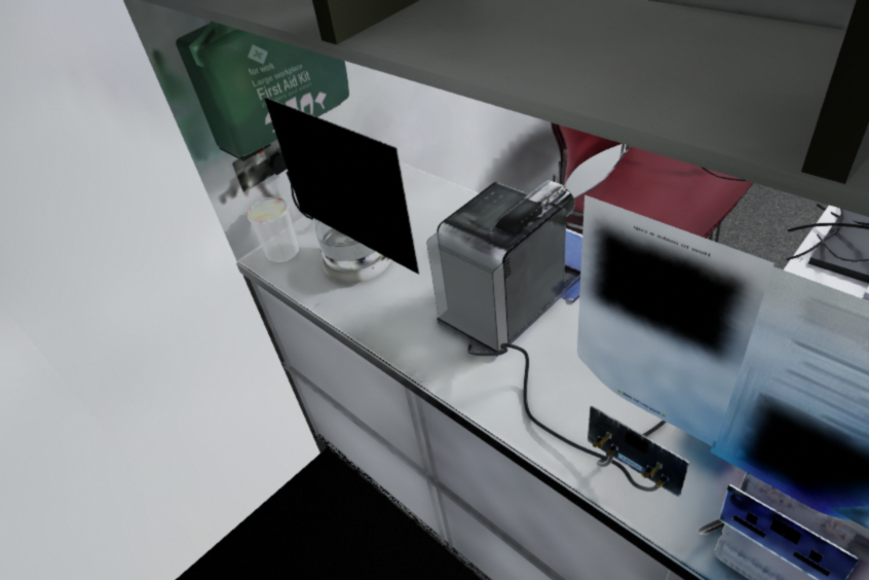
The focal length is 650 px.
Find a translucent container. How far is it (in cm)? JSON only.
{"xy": [265, 212], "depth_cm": 160.7}
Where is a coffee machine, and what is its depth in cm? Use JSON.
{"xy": [506, 248], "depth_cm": 119.1}
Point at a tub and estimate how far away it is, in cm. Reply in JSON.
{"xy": [271, 242], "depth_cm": 162.5}
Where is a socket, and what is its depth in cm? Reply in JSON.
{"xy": [808, 549], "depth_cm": 76.4}
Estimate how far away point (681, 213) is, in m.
2.097
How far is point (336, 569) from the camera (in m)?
2.024
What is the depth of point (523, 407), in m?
1.234
